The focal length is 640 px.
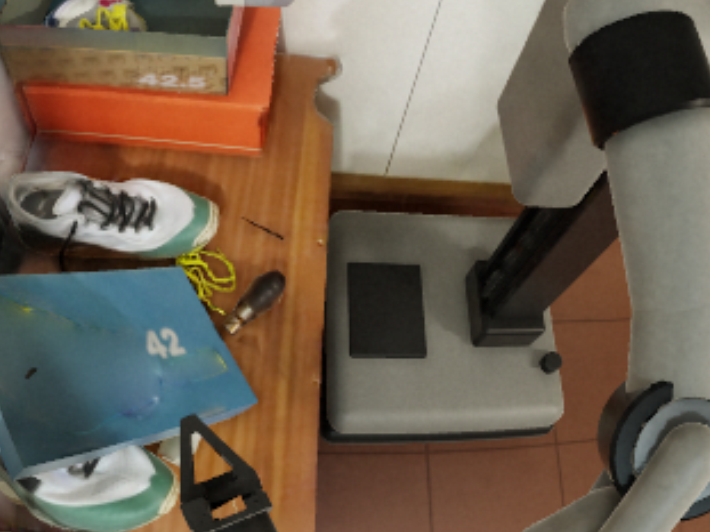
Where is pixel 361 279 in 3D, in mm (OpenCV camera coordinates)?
(13, 27, 1277)

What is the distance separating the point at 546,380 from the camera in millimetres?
1241

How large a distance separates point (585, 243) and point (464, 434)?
52.7 cm

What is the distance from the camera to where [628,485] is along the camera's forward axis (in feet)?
1.071

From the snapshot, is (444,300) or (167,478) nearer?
(167,478)

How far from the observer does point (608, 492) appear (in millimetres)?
354

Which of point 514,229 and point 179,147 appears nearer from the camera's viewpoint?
point 179,147

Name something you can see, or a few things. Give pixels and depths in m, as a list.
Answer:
- orange shoe box (243,124): 0.907 m
- blue lid (122,375): 0.683 m

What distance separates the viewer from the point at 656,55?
0.321 meters

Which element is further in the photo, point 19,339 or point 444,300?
point 444,300

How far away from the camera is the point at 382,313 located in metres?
1.252

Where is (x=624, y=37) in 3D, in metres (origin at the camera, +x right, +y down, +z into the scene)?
(0.156, -0.127, 0.329)

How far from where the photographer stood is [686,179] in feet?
1.052

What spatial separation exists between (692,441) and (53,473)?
0.579 metres

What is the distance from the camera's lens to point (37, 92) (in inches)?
32.87

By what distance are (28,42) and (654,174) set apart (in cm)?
77.7

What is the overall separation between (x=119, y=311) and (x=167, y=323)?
66 millimetres

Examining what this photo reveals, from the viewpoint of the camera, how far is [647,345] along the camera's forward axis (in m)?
0.339
